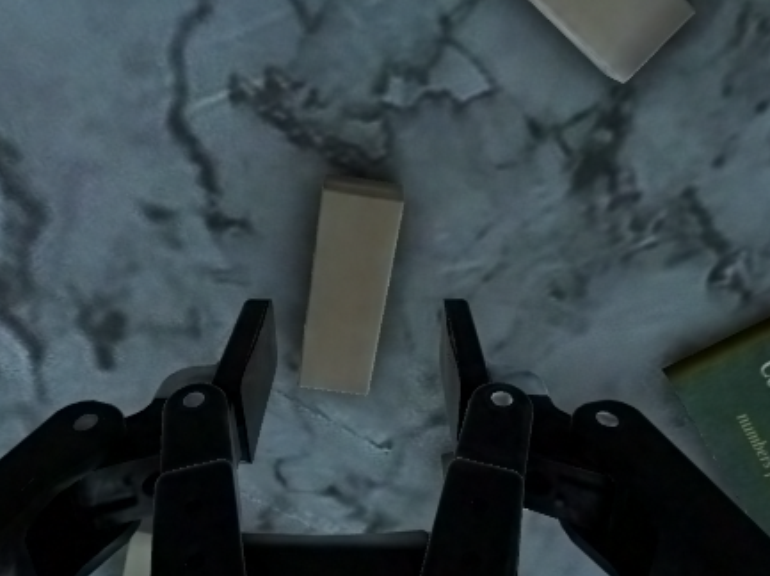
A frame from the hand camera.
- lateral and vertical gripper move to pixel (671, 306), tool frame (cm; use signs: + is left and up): [-11, -2]
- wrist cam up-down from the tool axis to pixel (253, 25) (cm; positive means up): +8
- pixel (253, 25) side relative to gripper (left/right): left
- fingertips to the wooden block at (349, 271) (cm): 3
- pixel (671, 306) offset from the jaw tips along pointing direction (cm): 4
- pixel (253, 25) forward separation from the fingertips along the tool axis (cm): 4
